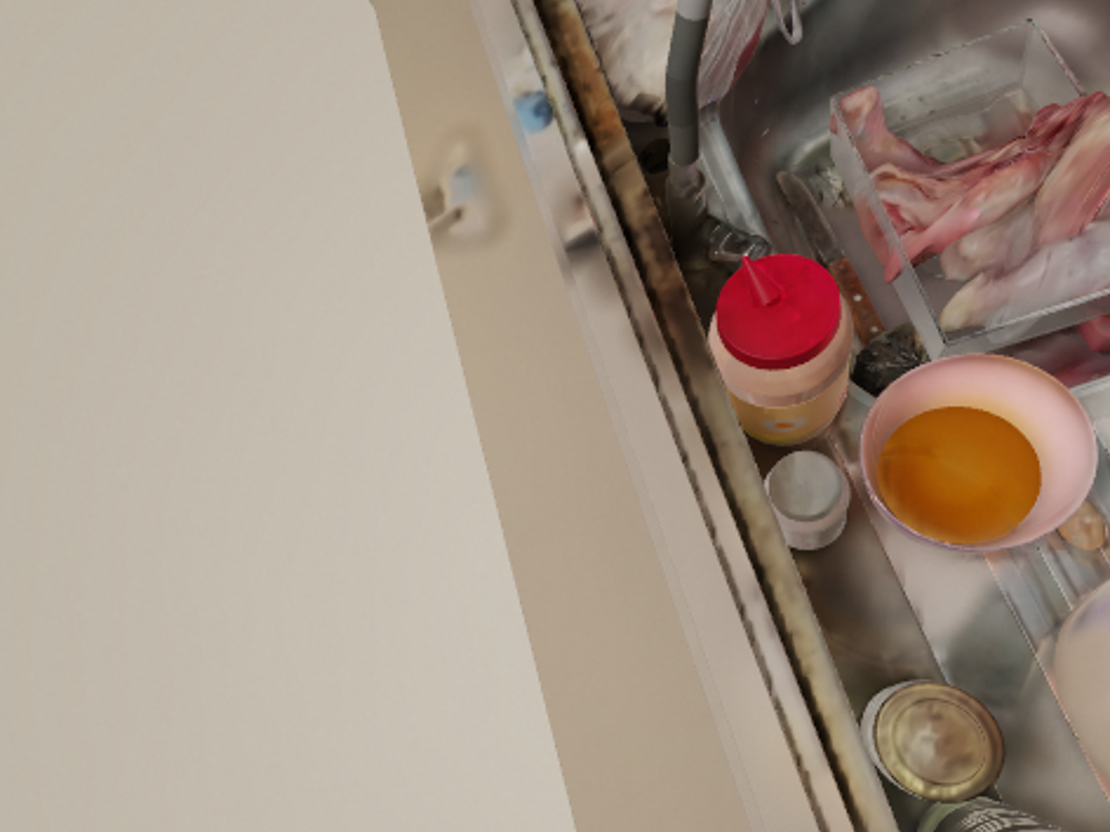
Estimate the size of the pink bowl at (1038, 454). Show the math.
True size ~ 12.4 cm
Opposite edges: (958, 355), (997, 549)
Size in the image = sqrt((997 - 958)**2 + (549 - 355)**2) = 198 px
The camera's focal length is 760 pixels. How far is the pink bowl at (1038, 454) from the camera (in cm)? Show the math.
Distance = focal length * true size / size in the image = 760 * 12.4 / 198 = 47.6 cm
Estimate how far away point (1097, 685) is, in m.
0.377
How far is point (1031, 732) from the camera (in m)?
0.456
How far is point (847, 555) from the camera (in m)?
0.508
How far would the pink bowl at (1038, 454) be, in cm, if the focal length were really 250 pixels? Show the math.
Distance = focal length * true size / size in the image = 250 * 12.4 / 198 = 15.7 cm
